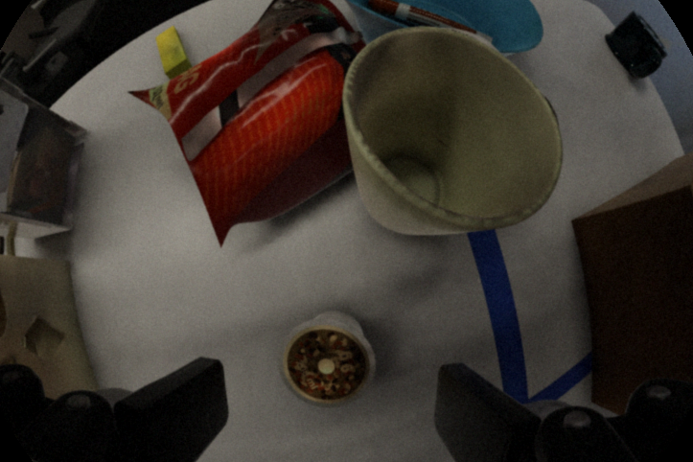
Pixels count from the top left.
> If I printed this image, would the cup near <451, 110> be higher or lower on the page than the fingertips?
higher
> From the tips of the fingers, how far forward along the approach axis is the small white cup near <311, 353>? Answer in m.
0.048
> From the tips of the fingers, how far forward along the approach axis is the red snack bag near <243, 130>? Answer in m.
0.028
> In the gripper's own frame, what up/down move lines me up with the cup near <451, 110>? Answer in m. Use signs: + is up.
0.119
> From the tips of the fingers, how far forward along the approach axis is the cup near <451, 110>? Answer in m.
0.041
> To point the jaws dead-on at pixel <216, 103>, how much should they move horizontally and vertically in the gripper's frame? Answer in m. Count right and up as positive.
(-0.055, 0.110)
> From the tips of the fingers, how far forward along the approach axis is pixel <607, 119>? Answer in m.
0.097
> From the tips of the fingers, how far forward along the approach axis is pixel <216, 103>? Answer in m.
0.021
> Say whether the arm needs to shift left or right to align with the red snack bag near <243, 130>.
left
